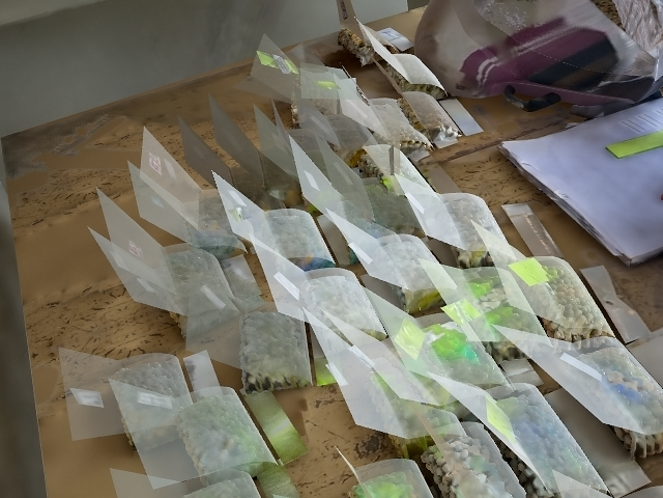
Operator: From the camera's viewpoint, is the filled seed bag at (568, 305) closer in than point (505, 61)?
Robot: yes
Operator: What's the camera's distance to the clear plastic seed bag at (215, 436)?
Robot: 62.6 cm, roughly.
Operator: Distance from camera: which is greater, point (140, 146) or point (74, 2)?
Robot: Point (74, 2) is more distant.
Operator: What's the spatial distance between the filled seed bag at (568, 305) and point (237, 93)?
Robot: It's about 63.0 cm.
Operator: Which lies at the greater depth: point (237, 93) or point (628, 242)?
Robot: It would be point (237, 93).
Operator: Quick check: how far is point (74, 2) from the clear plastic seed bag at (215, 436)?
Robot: Straight line: 93.7 cm.
